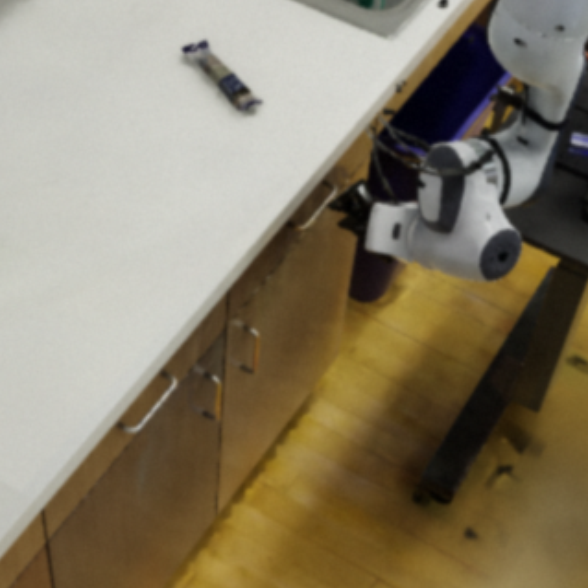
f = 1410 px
Question: please estimate depth for the wrapped snack bar seen at [244, 98]
Answer: 2.06 m.

Question: For this image, determine the depth of pixel [467, 517].
Answer: 2.66 m.

Question: Does pixel [146, 30] fall at a range of less than 3 m from the camera?
Answer: Yes.

Question: Give the depth of pixel [443, 24] relative to the camera.
Answer: 2.23 m.

Question: Report the point-to-point distance between the wrapped snack bar seen at [244, 98] and pixel [146, 30].
Answer: 0.22 m.

Question: Where along the depth axis is pixel [469, 360], counting from the camera?
Answer: 2.89 m.

